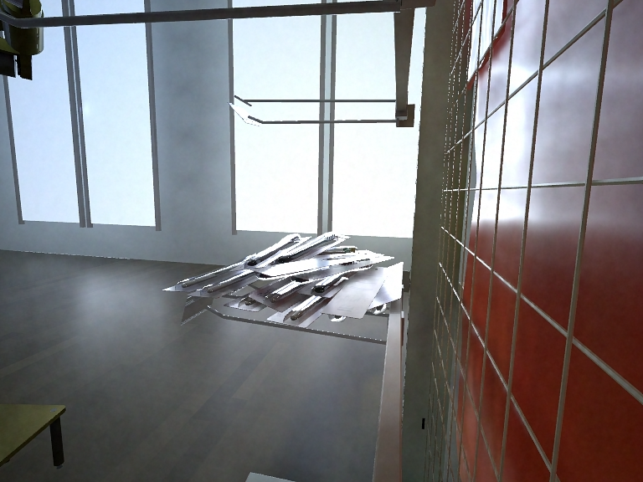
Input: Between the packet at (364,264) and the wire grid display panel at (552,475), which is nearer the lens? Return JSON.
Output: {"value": "wire grid display panel"}
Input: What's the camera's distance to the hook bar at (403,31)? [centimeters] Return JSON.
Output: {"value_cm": 26.8}
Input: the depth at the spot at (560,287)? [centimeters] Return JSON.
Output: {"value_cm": 22.7}
